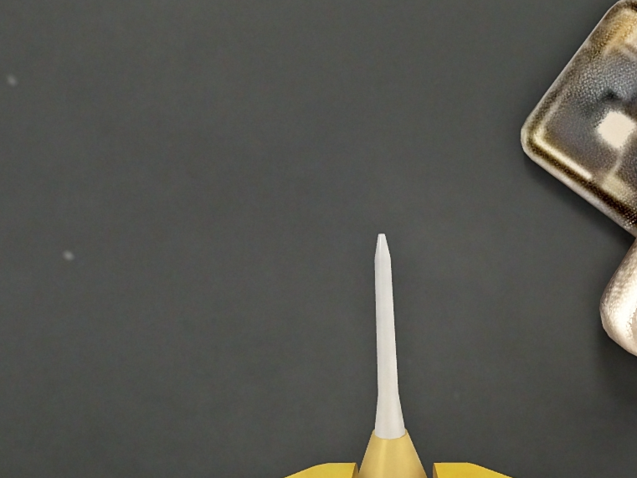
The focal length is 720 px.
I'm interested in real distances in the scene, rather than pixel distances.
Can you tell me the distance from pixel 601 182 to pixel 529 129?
0.050 feet

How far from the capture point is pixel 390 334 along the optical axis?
0.087 meters

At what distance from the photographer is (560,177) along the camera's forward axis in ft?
0.393

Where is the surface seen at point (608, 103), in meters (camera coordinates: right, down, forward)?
(0.048, -0.023, 0.118)

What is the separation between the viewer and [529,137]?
11.9 centimetres

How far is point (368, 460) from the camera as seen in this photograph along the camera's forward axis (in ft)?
0.291

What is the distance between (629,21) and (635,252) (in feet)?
0.124

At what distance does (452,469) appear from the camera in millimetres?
87

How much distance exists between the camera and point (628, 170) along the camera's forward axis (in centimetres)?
11.9

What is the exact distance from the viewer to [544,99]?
0.388 ft

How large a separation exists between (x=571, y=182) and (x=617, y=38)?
2.5 centimetres

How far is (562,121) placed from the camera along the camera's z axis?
11.9cm

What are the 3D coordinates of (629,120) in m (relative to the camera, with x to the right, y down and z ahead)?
(0.052, -0.020, 0.118)

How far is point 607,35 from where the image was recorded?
0.381 ft

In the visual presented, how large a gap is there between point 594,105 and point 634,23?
1.5 cm

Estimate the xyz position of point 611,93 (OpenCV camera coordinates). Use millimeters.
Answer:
(49, -24, 117)

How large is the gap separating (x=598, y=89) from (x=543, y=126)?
0.42 inches
